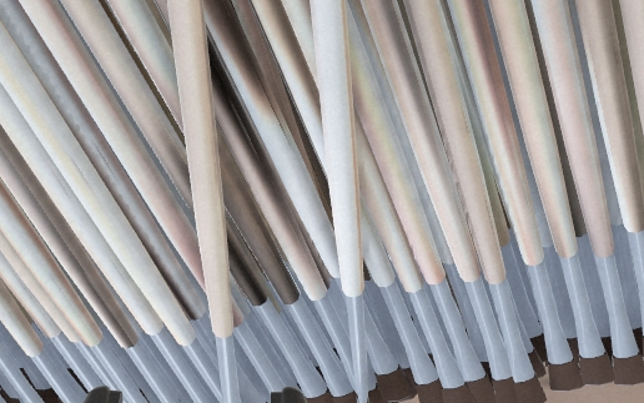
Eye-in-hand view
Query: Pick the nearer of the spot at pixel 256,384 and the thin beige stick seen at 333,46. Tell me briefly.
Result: the thin beige stick seen at 333,46
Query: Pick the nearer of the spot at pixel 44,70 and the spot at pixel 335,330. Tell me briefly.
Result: the spot at pixel 44,70
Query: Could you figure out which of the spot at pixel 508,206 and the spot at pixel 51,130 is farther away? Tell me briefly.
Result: The spot at pixel 508,206 is the more distant one.
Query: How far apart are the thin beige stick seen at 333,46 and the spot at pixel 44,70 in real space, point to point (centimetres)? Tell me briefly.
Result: Approximately 3.8 cm.
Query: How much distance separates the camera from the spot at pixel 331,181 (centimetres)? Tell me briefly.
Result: Looks like 15.5 cm.
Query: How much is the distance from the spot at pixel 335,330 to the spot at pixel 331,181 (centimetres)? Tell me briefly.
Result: My estimate is 4.2 cm.
